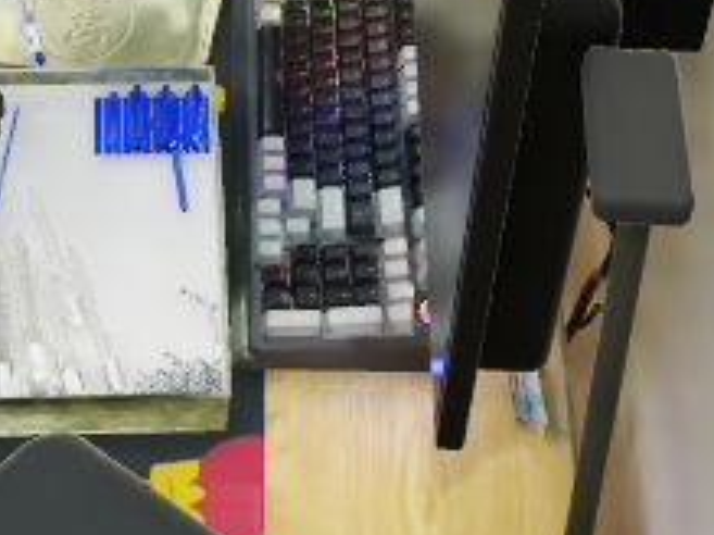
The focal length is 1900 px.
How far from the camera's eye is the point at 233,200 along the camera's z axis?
131.2cm

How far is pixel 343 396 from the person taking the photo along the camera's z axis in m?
1.208

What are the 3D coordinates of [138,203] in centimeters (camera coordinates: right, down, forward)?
(-15.1, -4.4, 130.5)

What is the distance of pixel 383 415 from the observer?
120.0 centimetres

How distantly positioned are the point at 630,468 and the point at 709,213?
9.56 inches

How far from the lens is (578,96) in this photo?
85.3 cm

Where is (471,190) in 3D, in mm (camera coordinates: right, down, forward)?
(50, -34, 851)

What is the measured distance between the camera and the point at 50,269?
1258mm

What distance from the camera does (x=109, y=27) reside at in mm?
1428

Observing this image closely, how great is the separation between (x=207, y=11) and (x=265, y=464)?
42.8 cm

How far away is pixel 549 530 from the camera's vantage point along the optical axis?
1151mm

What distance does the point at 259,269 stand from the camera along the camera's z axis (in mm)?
1249
